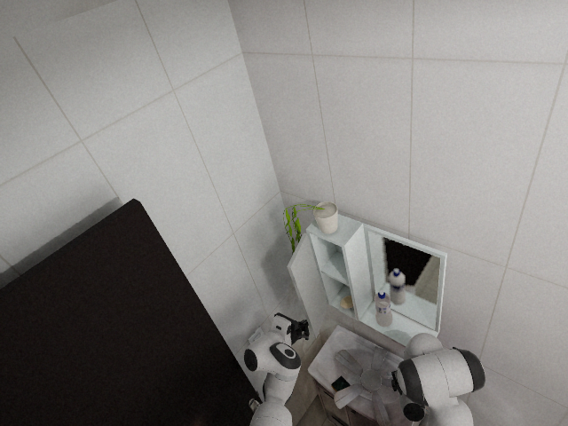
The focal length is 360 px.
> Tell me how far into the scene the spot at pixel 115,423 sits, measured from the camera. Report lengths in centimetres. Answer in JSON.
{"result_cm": 97}
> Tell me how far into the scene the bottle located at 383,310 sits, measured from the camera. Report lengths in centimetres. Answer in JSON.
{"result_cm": 132}
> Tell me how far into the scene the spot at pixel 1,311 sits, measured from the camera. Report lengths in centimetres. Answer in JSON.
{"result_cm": 68}
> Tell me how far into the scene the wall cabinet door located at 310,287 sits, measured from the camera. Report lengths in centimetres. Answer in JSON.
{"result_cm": 132}
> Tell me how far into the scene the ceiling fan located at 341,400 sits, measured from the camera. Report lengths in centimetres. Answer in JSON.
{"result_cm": 157}
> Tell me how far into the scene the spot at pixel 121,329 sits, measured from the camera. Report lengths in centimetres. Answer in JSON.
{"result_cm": 89}
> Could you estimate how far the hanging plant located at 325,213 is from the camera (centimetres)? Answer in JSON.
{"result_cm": 117}
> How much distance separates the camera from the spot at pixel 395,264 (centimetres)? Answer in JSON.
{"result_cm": 123}
